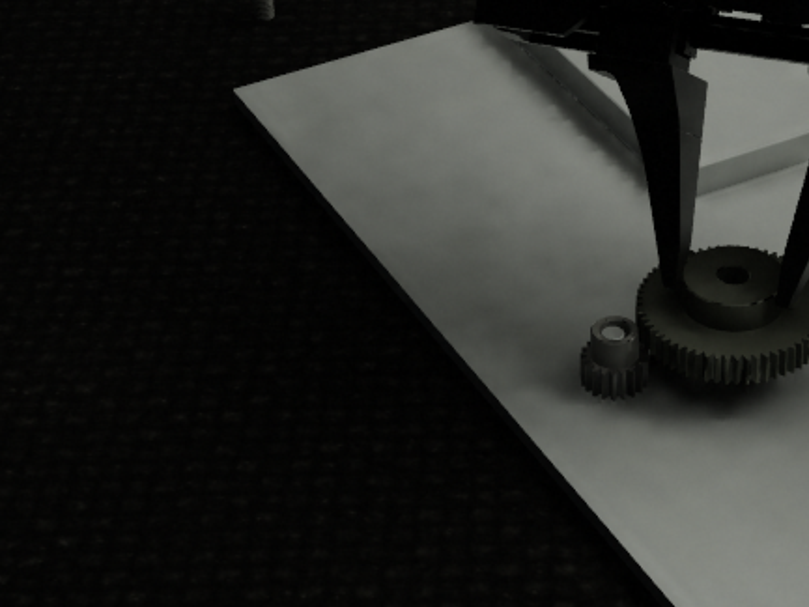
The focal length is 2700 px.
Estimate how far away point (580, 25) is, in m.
0.86
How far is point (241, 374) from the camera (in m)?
0.90
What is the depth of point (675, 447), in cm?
85.3
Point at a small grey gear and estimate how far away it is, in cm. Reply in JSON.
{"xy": [604, 359], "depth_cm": 87.0}
